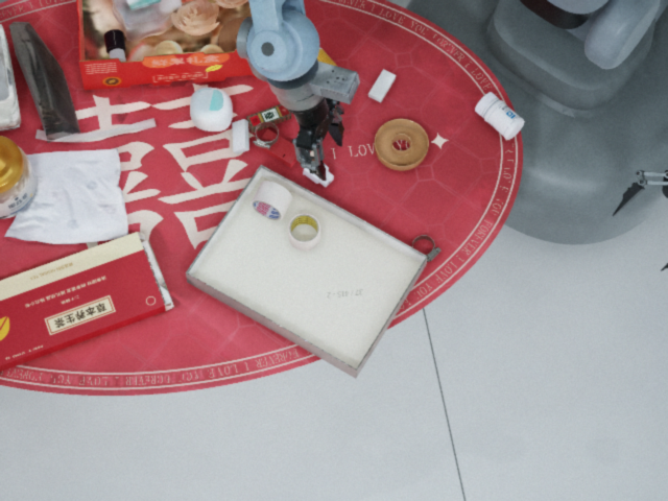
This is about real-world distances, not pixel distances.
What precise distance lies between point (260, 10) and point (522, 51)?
2.281ft

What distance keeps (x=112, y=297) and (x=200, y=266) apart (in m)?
0.14

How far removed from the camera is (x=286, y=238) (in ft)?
8.39

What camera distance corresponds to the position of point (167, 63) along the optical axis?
8.521 ft

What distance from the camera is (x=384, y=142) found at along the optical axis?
2628 mm

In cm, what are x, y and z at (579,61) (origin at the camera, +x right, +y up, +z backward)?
(40.4, 31.1, -279.7)

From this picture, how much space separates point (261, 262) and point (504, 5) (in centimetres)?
64.9

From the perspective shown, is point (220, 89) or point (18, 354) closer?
point (18, 354)

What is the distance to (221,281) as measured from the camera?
99.46 inches

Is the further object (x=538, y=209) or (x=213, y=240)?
(x=538, y=209)

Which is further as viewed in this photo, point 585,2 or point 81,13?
point 81,13

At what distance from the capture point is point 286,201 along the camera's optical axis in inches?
99.95

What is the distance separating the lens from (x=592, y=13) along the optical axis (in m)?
2.60

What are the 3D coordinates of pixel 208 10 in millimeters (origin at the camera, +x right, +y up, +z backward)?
(-197, 374, -2663)

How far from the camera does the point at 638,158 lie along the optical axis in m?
2.82

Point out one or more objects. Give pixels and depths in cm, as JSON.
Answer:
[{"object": "white rounded container", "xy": [212, 117], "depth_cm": 258.6}, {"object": "flat red box", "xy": [56, 289], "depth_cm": 248.9}, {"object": "peach artificial flower", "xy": [189, 19], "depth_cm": 263.3}, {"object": "white cloth", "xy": [80, 197], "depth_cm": 257.0}, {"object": "shallow open box", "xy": [365, 269], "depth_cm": 254.1}, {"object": "brown ring dish", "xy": [420, 137], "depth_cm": 263.4}]

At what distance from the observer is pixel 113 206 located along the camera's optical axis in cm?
256.7

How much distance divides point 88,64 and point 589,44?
757 mm
